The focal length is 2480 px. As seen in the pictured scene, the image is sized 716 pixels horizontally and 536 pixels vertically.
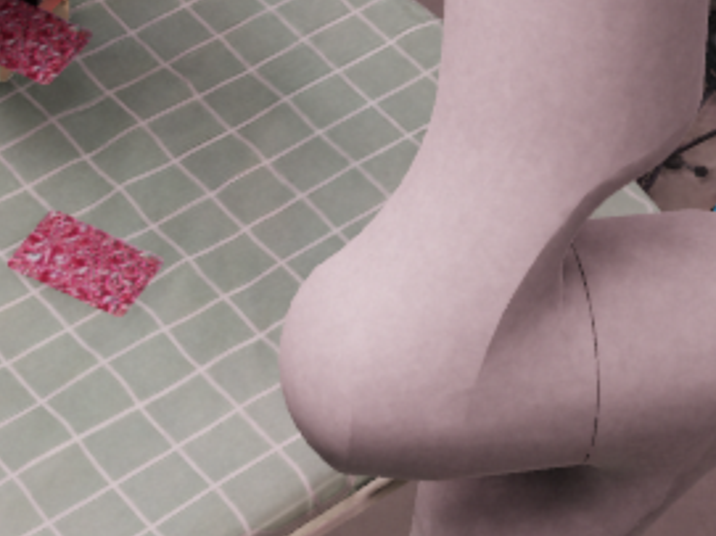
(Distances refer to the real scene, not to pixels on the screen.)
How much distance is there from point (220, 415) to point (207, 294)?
0.096 metres

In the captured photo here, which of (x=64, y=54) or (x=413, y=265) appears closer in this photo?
(x=413, y=265)

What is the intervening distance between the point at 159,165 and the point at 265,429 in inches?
9.05

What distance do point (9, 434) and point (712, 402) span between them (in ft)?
1.809

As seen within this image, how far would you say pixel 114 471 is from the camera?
1.486 m

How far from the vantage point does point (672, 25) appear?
39.41 inches

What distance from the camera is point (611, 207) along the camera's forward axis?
164.8cm

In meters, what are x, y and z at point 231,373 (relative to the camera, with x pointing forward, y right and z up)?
(1.540, -0.079, -0.066)

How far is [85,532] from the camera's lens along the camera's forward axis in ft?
4.788

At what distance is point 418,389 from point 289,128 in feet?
2.111

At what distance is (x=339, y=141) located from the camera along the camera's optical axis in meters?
1.669

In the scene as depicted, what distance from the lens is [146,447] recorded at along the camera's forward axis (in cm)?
150.0

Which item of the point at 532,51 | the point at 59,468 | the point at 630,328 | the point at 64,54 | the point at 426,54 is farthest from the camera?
the point at 426,54

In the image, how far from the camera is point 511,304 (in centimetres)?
104.0

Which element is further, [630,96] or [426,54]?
[426,54]

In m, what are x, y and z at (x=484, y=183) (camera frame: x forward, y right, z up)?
(1.031, 0.053, 0.035)

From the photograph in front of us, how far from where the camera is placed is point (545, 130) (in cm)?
101.1

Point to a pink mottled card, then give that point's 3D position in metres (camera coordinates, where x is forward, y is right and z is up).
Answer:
(43, 38), at (1.606, -0.203, 0.148)
